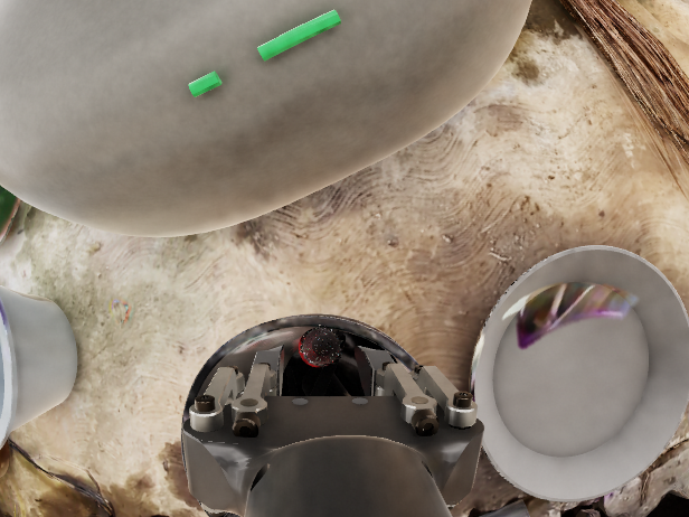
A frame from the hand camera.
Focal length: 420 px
nearer of the small brush at x=314, y=342 and the pale blue tub at x=16, y=366 = the small brush
distance from camera to the light grey basin at x=537, y=377 = 37 centimetres
the spot at x=596, y=449 camera distance = 35 centimetres
the spot at x=614, y=223 z-depth = 38 centimetres
the spot at x=290, y=368 range from camera = 40 centimetres
the spot at x=447, y=332 distance from lens = 40 centimetres
the spot at x=475, y=495 observed depth = 37 centimetres
true distance the small brush at x=314, y=342 to the light grey basin at x=537, y=377 = 27 centimetres
